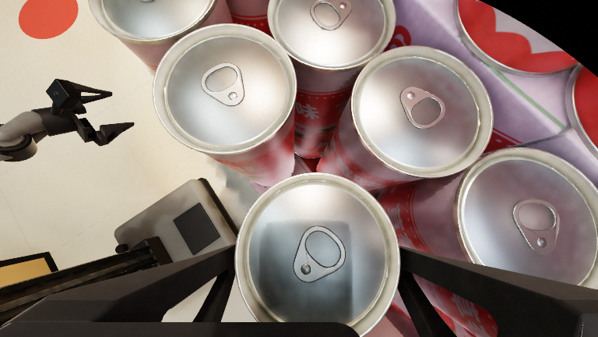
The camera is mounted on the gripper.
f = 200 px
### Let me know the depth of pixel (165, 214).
97.0 centimetres

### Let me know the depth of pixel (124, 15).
12.1 centimetres

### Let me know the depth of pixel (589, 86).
10.0 centimetres

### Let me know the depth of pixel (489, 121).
11.2 centimetres

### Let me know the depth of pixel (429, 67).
11.9 centimetres

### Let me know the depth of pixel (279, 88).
11.5 centimetres

